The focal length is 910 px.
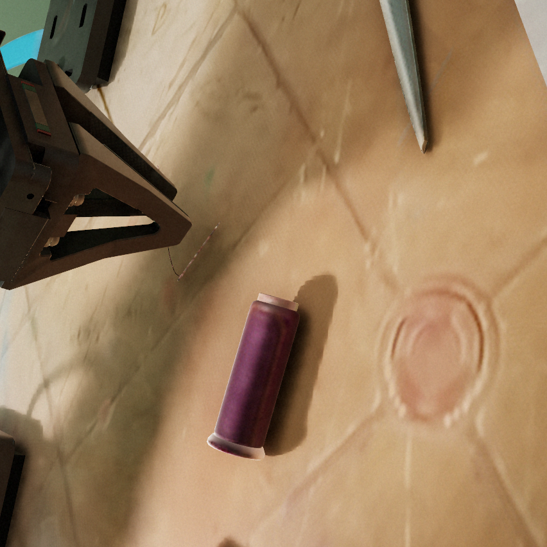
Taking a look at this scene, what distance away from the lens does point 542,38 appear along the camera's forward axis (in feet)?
0.754

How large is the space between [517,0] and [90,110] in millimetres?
185

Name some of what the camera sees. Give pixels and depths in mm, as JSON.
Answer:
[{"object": "purple thread spool", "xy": [272, 312], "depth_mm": 344}]

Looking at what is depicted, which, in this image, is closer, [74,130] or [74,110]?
[74,130]

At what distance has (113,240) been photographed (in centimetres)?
37.5

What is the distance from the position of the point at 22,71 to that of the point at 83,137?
0.054 m

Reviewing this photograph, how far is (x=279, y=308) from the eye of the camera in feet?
1.132

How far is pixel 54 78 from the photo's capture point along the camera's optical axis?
356mm

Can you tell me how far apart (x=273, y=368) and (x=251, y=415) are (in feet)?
0.063

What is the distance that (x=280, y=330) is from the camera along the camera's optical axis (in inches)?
13.57

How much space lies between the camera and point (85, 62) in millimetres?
522

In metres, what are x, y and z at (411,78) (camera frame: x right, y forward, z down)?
(0.050, 0.331, -0.071)

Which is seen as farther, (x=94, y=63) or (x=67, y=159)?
(x=94, y=63)

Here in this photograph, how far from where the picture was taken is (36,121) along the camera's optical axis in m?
0.319

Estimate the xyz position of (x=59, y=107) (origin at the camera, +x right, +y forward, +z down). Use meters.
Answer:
(-0.080, 0.339, -0.062)

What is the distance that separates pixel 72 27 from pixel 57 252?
0.232 meters

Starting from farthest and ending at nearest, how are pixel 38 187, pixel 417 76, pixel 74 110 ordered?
pixel 74 110 > pixel 417 76 > pixel 38 187

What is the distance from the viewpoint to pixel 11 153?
0.301 m
